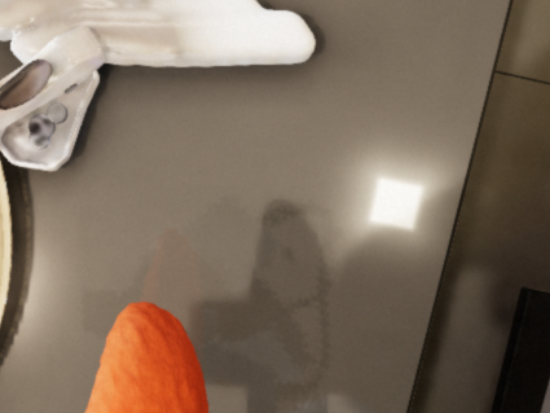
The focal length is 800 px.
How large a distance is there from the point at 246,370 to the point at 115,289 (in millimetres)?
63

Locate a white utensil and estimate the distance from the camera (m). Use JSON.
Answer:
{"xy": [128, 30], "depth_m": 0.290}

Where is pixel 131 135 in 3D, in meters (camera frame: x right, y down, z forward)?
(-0.058, -0.028, 0.315)

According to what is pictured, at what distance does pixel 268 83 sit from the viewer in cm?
32.0

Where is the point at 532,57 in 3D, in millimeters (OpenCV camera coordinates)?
(385, -224, 1273)

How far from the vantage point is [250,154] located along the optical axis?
12.59 inches

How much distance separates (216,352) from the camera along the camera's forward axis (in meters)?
0.321

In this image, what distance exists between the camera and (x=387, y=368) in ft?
1.079

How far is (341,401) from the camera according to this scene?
0.328 metres

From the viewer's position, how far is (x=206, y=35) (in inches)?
11.55

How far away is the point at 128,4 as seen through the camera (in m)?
0.294

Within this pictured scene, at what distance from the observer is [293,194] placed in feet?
1.057
